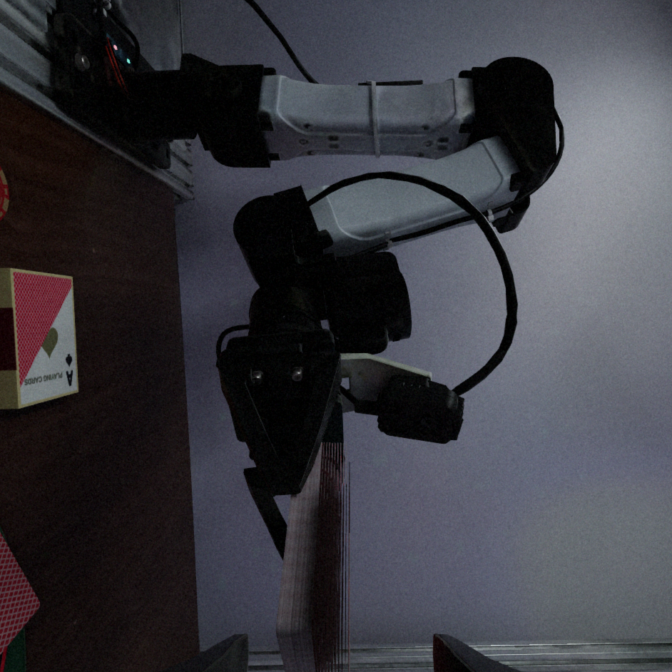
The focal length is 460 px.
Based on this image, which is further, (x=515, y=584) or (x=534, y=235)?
(x=515, y=584)

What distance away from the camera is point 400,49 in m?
0.664

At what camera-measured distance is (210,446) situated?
28.71 inches

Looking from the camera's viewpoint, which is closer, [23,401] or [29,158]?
[23,401]

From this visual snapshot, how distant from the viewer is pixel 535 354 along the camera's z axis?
69.8cm

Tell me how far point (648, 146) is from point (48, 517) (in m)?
0.856

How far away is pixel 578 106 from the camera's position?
0.662 meters

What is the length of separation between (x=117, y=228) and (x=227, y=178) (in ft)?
0.855

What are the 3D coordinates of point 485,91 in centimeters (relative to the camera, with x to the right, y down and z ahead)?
(13.0, -21.3, 39.5)

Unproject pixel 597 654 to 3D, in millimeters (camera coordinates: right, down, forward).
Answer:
(409, 498, 703)

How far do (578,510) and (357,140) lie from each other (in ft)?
2.154

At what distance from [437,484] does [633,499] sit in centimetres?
31.3

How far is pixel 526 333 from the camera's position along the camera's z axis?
2.282 feet

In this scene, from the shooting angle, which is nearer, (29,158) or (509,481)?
(29,158)

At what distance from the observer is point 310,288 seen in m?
0.382

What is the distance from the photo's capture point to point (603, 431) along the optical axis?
0.706 meters

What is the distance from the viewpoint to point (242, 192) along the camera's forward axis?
691mm
